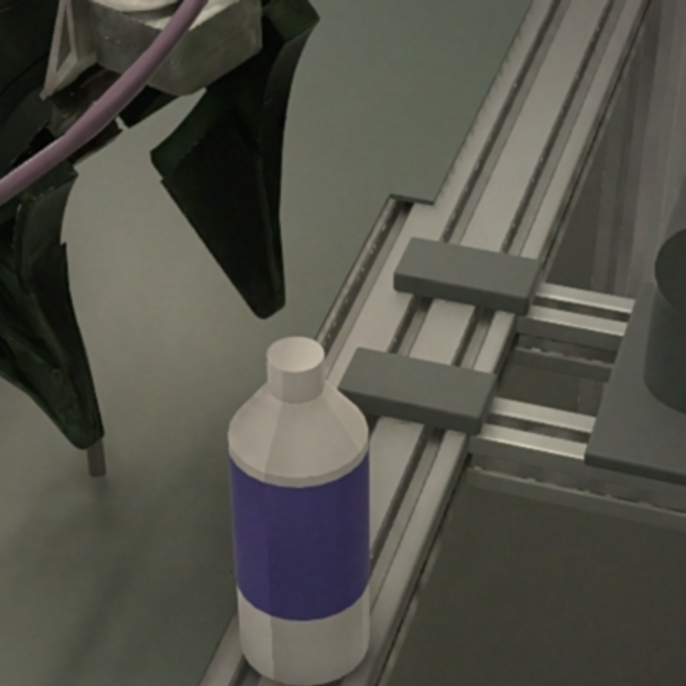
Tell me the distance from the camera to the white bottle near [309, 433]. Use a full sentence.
Measured from the camera, the white bottle near [309, 433] is 714 mm away.

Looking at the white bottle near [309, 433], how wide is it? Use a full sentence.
For the white bottle near [309, 433], the width is 49 mm.

